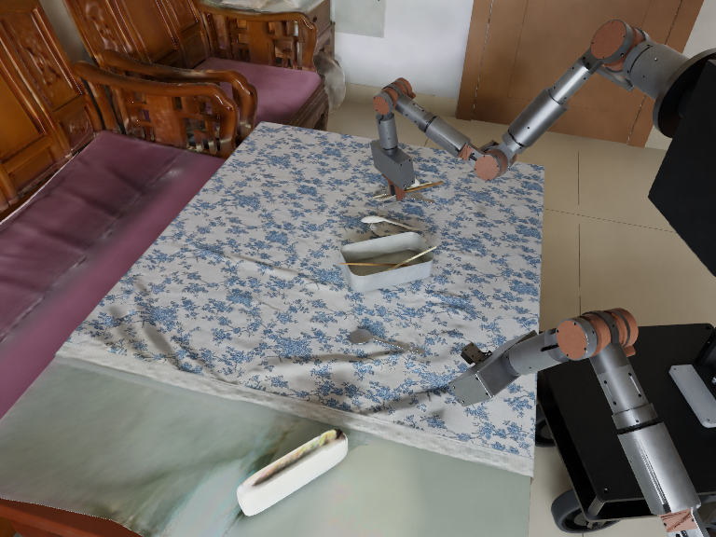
[request] Is the surface at column 133, row 238 more than 3 metres from where the picture was taken? Write 1 for yes and 0 for no.
[reply] 0
[request] Relative to the camera, is the surface at column 308, row 207 farther off than the surface at column 372, row 313? Write 1 for yes and 0 for no.
[reply] 1
[request] From where this photo was taken, how far away is the surface at column 708, row 254 (m)?
[reply] 0.96
